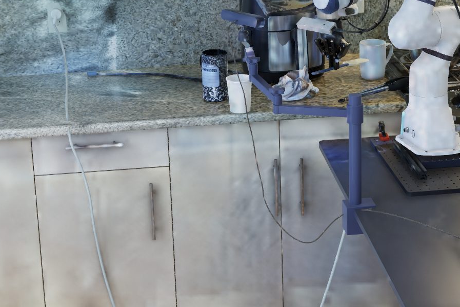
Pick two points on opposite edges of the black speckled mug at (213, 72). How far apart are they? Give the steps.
True size ≈ 17.8 cm
Edges: (213, 49), (215, 102)
Size in the image = sqrt((215 - 213)^2 + (102 - 49)^2) = 53 px
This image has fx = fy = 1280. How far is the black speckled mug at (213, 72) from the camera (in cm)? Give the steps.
Distance from the camera = focal length * true size / size in the image = 1280 * 17.8 / 53 = 429.9 cm
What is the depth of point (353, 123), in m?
3.345
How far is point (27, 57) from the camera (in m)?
4.587
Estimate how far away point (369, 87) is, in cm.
429.8
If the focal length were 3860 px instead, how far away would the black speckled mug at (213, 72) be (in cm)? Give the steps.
Distance from the camera = focal length * true size / size in the image = 3860 * 17.8 / 53 = 1296.4 cm
